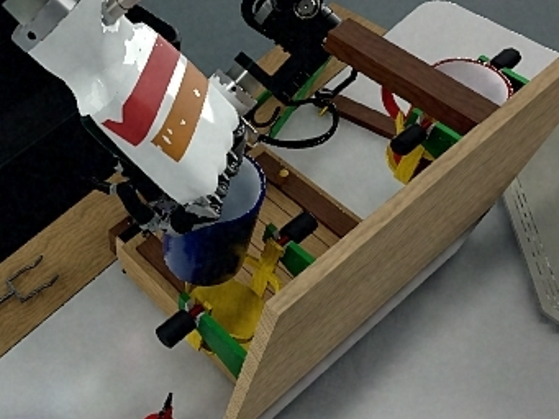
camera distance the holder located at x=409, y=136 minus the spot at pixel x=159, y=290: -11 cm
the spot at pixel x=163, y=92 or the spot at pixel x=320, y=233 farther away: the spot at pixel x=320, y=233
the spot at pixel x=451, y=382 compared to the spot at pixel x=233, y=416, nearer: the spot at pixel x=233, y=416
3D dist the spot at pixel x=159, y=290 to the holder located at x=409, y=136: 30 cm
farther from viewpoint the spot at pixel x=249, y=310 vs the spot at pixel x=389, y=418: the spot at pixel x=389, y=418
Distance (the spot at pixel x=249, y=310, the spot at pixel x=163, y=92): 28 cm
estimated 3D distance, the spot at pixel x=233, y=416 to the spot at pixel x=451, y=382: 33 cm
